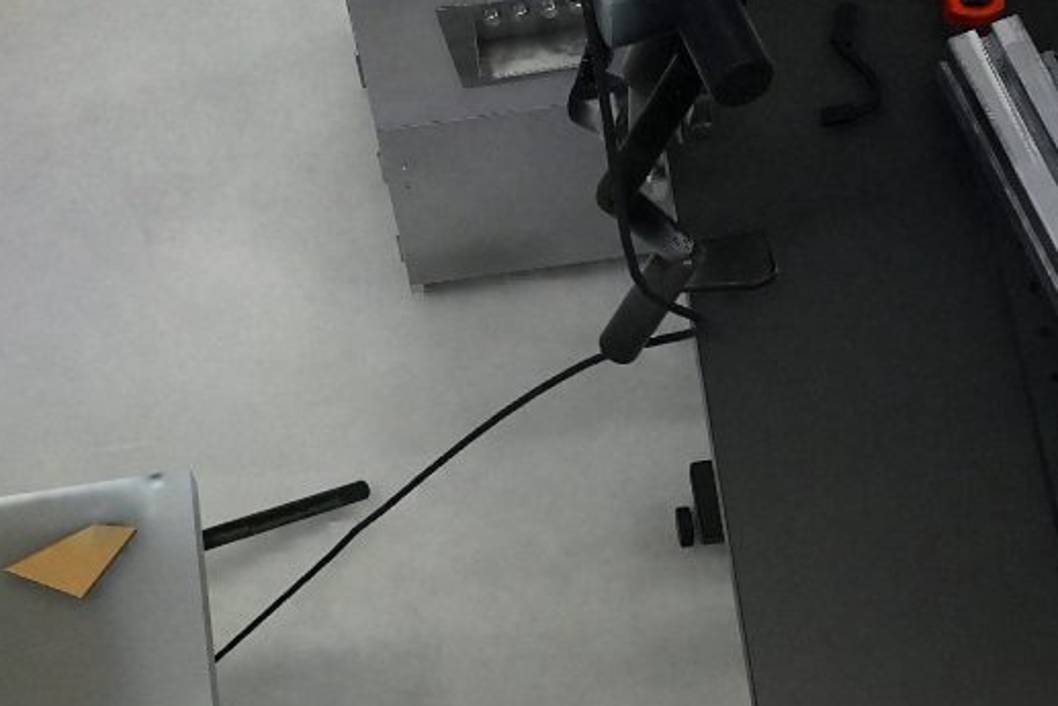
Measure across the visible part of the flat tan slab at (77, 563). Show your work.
True size: about 3.2 cm
Edge pixels: (65, 539), (91, 591)
Size in pixels = sqrt((91 - 65)^2 + (591 - 539)^2) = 58 px
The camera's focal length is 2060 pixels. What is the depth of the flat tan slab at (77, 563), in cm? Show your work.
Distance from the camera = focal length * true size / size in pixels = 2060 * 3.2 / 58 = 113.7 cm
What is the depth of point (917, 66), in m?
1.113
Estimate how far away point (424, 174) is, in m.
1.647
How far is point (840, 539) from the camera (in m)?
1.028
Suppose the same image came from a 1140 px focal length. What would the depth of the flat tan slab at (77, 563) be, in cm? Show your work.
Distance from the camera = focal length * true size / size in pixels = 1140 * 3.2 / 58 = 62.9 cm
